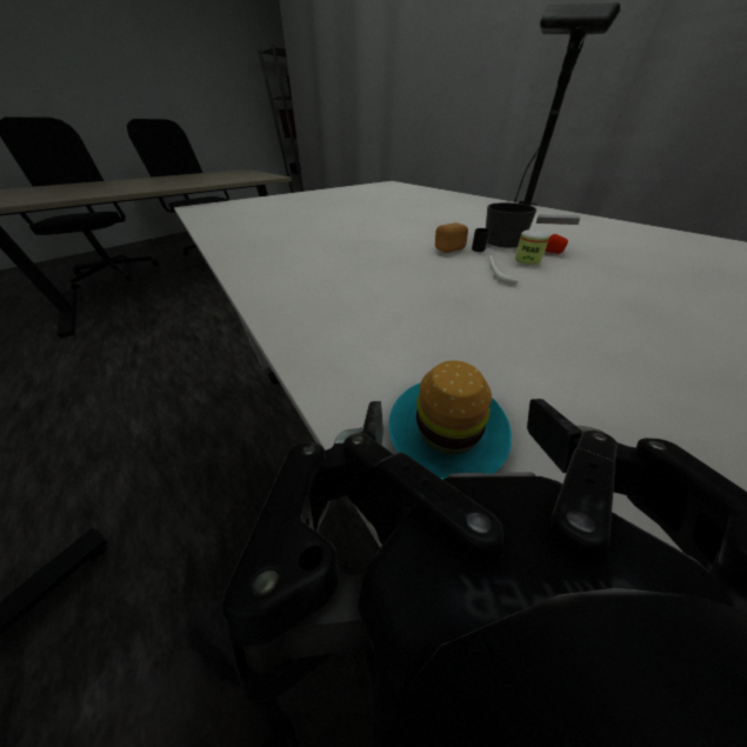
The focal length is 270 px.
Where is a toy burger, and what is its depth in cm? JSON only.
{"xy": [451, 386], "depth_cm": 17.2}
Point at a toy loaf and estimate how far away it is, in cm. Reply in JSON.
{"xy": [448, 238], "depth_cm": 51.2}
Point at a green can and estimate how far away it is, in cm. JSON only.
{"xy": [533, 254], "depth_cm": 47.1}
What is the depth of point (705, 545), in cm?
8.4
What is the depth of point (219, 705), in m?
0.602
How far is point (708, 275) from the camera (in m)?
0.446
